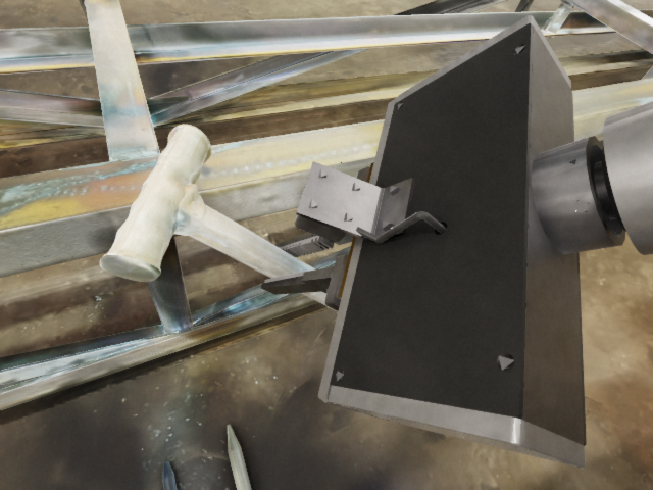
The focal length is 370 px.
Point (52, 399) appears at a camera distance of 53.6 cm.
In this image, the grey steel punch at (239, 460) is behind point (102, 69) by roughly 13.5 cm.
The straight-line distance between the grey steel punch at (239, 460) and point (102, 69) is 50.3 cm.
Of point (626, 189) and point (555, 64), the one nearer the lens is point (626, 189).
